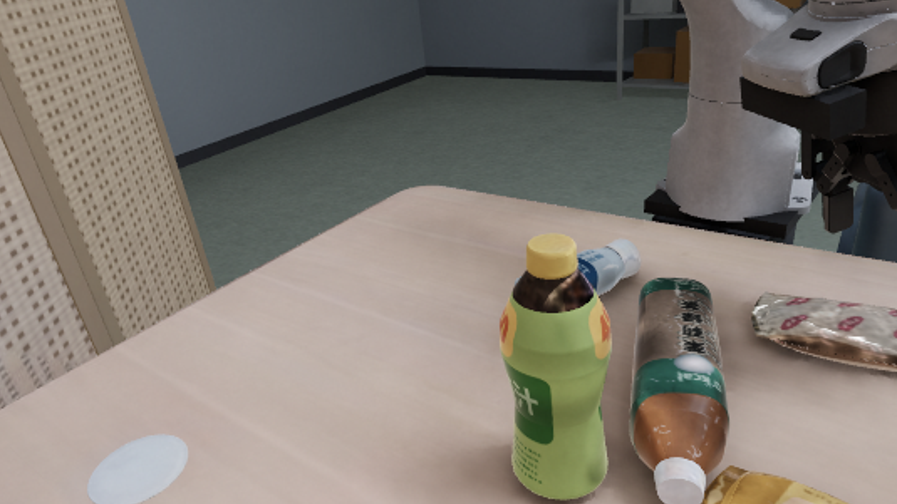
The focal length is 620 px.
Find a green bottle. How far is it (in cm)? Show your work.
Location: (567, 436)
Opposite edges: (509, 383), (603, 383)
Size in pixels = 603 − 509 = 94 px
True size ≈ 5.8 cm
Depth = focal length × true size / size in pixels = 620 × 5.8 / 94 = 38.3 cm
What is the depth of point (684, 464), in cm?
38.5
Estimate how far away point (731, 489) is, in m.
0.391
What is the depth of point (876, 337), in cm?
50.7
